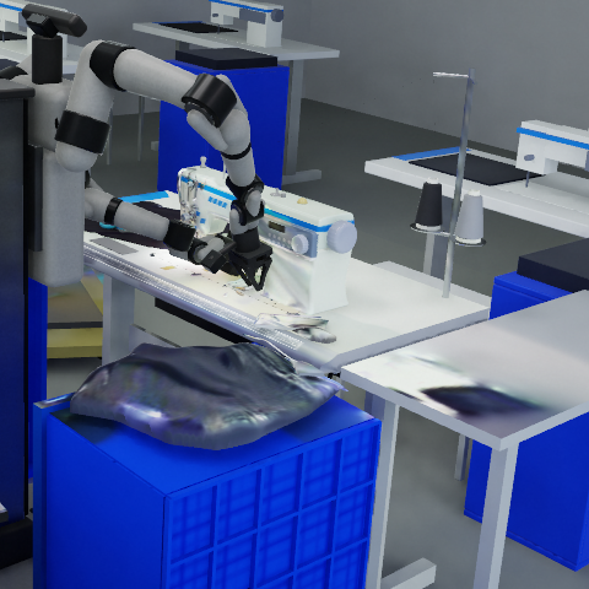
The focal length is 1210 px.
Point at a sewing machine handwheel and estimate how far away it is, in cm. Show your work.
Location: (344, 237)
Opposite edges: (336, 252), (347, 221)
Span in pixels = √((347 − 336)² + (252 − 221)²) = 33 px
Real span ≈ 7.2 cm
Depth = focal length × real span / span in pixels = 1210 × 7.2 / 33 = 264.0 cm
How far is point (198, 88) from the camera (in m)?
2.206
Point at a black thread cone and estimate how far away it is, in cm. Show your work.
Location: (428, 210)
Opposite edges: (428, 178), (428, 230)
Span in pixels = 230 − 178 = 52 px
Real span ≈ 12.0 cm
Depth = focal length × real span / span in pixels = 1210 × 12.0 / 52 = 279.2 cm
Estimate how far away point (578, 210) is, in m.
3.762
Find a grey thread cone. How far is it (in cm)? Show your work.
Location: (466, 223)
Opposite edges: (468, 188), (468, 242)
Span in pixels = 242 − 188 = 54 px
Real span ≈ 12.1 cm
Depth = focal length × real span / span in pixels = 1210 × 12.1 / 54 = 271.1 cm
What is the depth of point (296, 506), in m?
2.233
